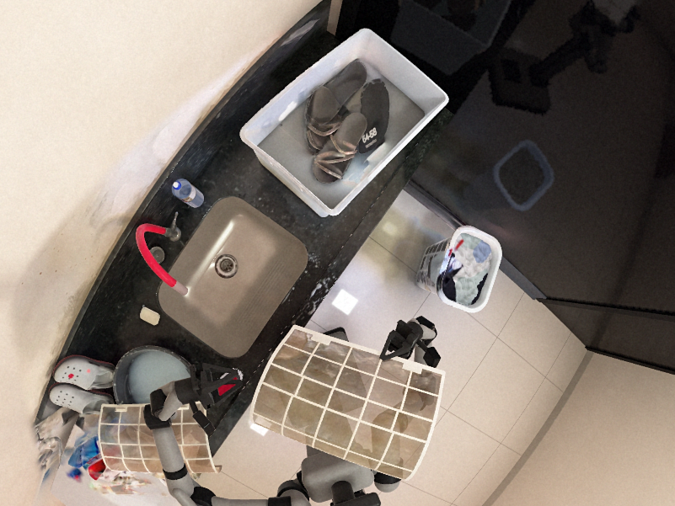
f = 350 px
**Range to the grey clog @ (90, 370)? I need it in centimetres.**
92.6 centimetres

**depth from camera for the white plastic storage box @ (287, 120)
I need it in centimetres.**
103.9 centimetres

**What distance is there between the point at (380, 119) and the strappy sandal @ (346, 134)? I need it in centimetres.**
12.8 centimetres

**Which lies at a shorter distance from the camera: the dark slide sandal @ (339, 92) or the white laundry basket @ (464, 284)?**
the dark slide sandal

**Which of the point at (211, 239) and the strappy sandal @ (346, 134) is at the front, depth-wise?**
the strappy sandal @ (346, 134)

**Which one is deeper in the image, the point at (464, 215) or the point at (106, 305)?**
the point at (464, 215)

